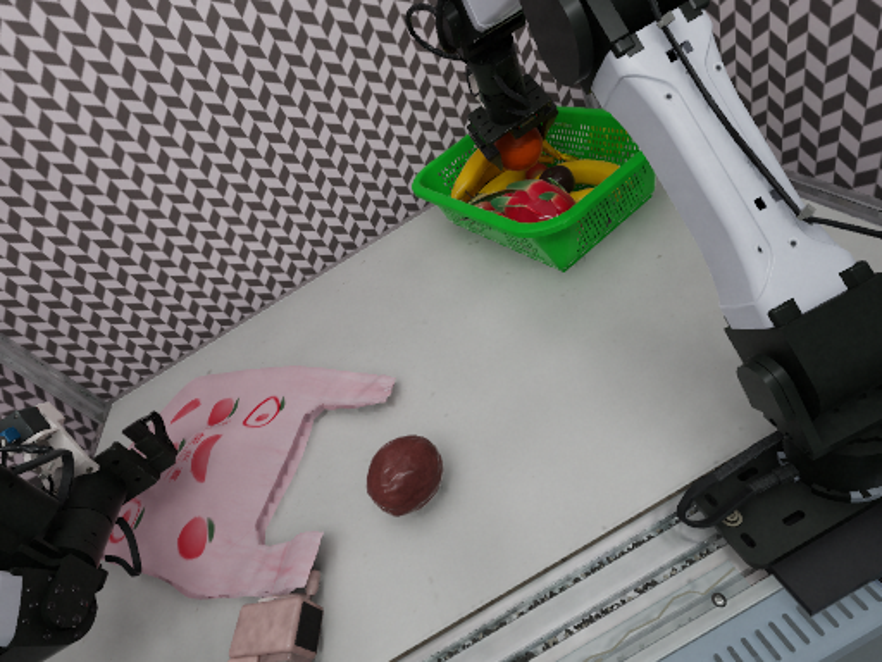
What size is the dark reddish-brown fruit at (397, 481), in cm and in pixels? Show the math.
True span: about 8.0 cm
Edges: (375, 504), (434, 445)
Span in pixels = sqrt((434 - 375)^2 + (504 - 445)^2) = 83 px
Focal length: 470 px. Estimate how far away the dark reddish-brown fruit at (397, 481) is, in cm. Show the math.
Depth = focal length * true span / span in pixels = 470 * 8.0 / 83 = 45.3 cm
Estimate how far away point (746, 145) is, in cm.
27.4
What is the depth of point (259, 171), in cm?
84.9
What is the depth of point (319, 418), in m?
0.660
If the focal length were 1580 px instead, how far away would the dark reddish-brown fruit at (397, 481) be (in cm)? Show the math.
Depth = focal length * true span / span in pixels = 1580 * 8.0 / 83 = 152.3 cm
